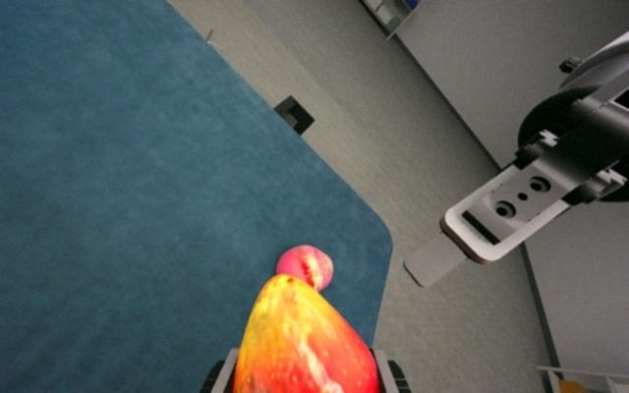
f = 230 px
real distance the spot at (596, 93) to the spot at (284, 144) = 0.43 m
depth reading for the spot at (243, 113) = 0.44 m
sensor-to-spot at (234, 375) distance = 0.11 m
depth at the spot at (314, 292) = 0.12 m
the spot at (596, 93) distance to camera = 0.07 m
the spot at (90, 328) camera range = 0.22 m
